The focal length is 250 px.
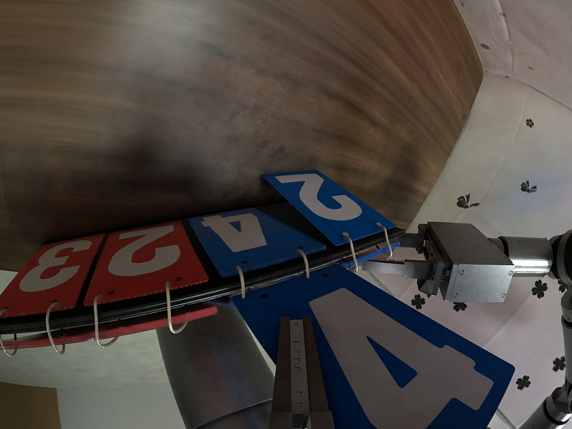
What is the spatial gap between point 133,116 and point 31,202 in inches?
5.73

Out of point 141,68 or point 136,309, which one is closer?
point 136,309

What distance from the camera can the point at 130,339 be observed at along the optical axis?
53.49 inches

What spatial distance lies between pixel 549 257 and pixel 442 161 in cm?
38.9

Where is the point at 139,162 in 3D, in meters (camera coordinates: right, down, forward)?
(-0.141, -0.050, 0.206)

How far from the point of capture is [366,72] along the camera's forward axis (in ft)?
0.89

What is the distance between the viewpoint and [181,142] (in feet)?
0.72

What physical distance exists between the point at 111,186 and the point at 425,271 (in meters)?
0.33

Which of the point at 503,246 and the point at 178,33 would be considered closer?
the point at 178,33

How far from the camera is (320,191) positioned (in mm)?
265

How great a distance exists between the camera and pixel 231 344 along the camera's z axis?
30.7cm

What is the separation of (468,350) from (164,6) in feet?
1.01

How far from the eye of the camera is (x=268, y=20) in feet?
0.61

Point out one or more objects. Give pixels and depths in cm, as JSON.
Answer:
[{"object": "flip scoreboard", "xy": [422, 371], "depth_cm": 7.8}]

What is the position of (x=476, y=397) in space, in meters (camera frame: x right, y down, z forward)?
(0.076, 0.073, 0.058)

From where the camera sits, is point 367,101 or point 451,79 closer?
point 367,101

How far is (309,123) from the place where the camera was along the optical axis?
279 mm

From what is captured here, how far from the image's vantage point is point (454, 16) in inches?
10.79
